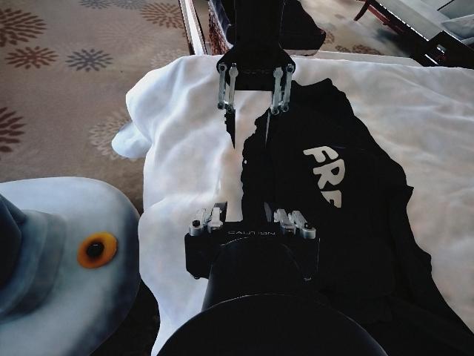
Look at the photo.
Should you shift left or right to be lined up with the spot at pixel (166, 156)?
left

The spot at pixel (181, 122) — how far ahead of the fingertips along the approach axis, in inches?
about 4.5 in

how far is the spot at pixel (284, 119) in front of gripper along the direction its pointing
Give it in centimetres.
about 11.8 cm

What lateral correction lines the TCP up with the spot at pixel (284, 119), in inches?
3.1 in to the right

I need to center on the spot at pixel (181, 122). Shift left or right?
left

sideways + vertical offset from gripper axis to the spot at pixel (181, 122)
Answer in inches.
4.7 in to the left / 5.0 in up

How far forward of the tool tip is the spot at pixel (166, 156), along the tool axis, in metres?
about 0.107 m

